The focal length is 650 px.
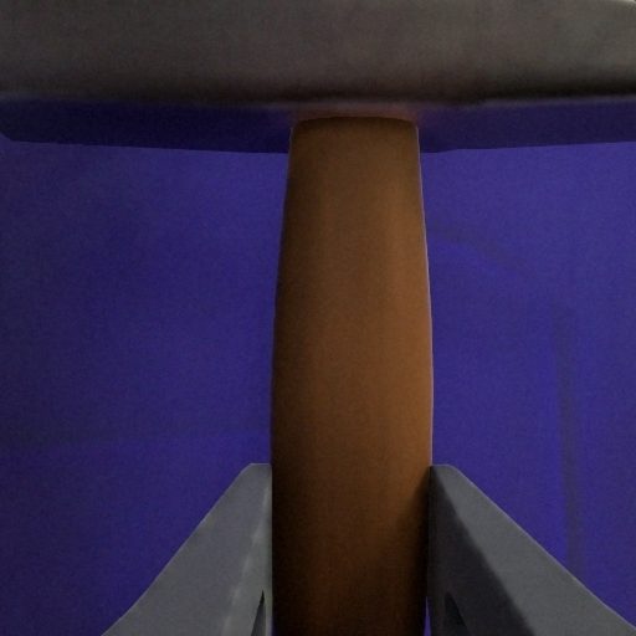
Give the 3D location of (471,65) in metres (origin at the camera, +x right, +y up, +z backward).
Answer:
(0.018, 0.030, -0.078)

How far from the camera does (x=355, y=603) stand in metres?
0.077

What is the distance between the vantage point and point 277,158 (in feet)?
0.468

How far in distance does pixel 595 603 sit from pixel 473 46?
0.062 meters

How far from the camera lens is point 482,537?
0.198 ft

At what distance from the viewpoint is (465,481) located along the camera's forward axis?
0.074 meters

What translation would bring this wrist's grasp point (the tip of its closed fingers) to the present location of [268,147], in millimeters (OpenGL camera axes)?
(-11, 49, -8)

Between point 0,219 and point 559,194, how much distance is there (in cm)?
12.9

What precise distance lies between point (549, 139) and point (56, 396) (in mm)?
99

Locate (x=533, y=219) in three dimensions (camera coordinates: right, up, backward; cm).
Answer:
(5.4, 2.5, -16.2)

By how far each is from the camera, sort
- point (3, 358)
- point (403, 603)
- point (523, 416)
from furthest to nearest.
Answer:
point (523, 416)
point (3, 358)
point (403, 603)

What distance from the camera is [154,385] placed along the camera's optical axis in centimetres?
13.2

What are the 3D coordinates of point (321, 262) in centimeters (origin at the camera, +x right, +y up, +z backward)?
(0.0, 0.7, -8.0)

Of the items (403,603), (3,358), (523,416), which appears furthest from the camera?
(523,416)

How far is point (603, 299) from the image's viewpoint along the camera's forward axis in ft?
0.548

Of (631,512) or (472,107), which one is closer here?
(472,107)

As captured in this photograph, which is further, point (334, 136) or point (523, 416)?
point (523, 416)

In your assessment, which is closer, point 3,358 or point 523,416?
point 3,358

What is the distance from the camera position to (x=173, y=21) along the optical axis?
0.257 feet

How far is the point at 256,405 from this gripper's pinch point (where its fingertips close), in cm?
5.6

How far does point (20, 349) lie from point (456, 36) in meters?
0.096

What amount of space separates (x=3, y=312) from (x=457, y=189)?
103mm

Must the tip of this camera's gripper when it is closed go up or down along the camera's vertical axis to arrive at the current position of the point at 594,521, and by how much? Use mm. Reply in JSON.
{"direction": "down", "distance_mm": 27}

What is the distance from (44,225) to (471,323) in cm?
9.6

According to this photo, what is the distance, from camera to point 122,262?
0.131 meters

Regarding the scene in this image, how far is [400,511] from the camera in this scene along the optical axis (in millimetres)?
79

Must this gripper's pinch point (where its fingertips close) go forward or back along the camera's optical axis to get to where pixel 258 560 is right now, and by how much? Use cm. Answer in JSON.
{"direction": "back", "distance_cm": 2.0}
